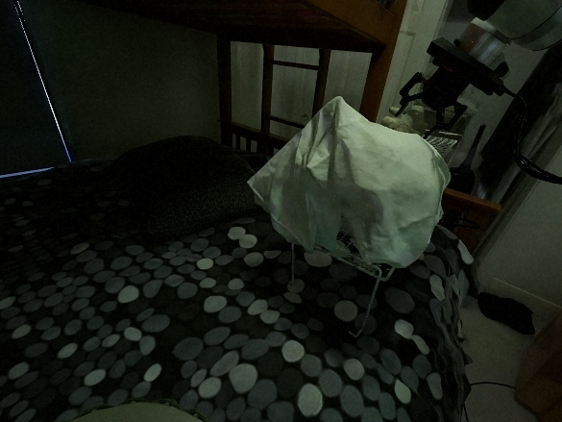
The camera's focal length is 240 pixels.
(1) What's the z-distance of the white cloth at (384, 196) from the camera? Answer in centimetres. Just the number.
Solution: 33.6
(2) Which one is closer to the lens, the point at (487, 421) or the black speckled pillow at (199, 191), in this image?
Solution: black speckled pillow at (199, 191)
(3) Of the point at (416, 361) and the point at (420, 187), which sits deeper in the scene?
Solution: point at (416, 361)
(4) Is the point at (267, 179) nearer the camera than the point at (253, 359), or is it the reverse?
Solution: point at (253, 359)
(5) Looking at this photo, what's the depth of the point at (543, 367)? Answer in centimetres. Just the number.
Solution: 95.0
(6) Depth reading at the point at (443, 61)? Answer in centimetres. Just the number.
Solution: 41.7
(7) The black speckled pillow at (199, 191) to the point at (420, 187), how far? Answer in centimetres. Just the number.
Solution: 67.1
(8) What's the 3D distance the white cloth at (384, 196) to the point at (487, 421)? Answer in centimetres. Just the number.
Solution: 143.7
